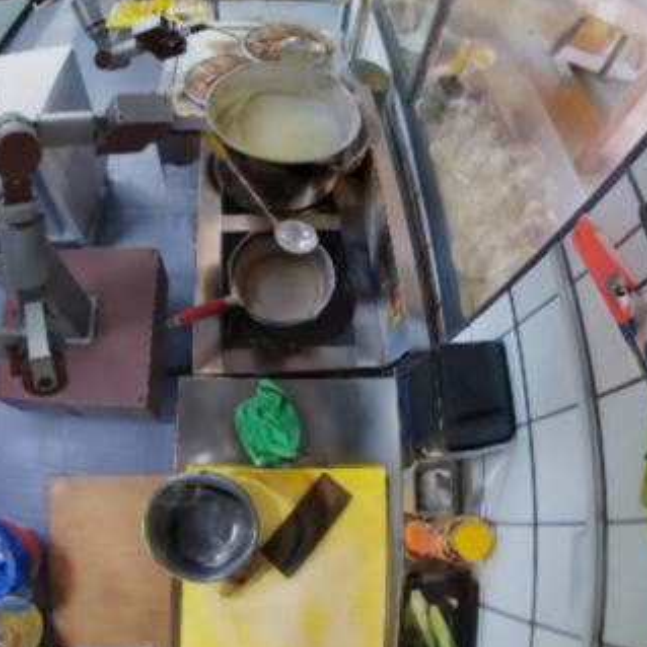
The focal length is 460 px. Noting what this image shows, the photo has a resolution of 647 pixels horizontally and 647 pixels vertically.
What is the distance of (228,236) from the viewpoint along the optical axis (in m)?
1.070

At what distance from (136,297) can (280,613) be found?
1111mm

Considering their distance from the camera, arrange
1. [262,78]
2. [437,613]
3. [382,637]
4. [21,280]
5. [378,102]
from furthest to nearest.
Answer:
[378,102] → [262,78] → [382,637] → [437,613] → [21,280]

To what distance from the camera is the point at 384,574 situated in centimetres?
82.9

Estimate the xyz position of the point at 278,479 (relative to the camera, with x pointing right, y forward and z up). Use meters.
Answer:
(-0.081, 0.868, -0.308)

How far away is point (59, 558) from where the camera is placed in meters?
1.361

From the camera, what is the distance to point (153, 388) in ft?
4.773

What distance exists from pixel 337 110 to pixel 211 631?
1214mm

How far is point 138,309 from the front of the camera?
1.454 meters

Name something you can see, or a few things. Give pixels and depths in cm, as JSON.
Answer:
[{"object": "green cloth", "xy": [274, 428], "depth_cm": 89.3}, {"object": "yellow cutting board", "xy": [327, 645], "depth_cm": 75.8}, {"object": "blue round container", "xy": [7, 554], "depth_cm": 119.1}, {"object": "saucepan", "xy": [305, 278], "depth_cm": 103.5}, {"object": "black box", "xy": [473, 408], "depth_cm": 66.4}, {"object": "dark cleaver", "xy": [301, 534], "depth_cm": 83.0}]

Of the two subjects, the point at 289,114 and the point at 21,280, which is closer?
the point at 21,280

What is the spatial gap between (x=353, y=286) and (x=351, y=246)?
0.109 meters

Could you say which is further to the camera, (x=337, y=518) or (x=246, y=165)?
(x=246, y=165)

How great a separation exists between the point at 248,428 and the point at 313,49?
2.694 ft

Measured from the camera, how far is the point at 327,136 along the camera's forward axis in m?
1.064

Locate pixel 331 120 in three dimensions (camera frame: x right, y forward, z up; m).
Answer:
(0.032, 1.088, 0.510)

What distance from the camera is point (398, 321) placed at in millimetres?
938

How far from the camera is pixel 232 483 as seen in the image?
2.586 ft
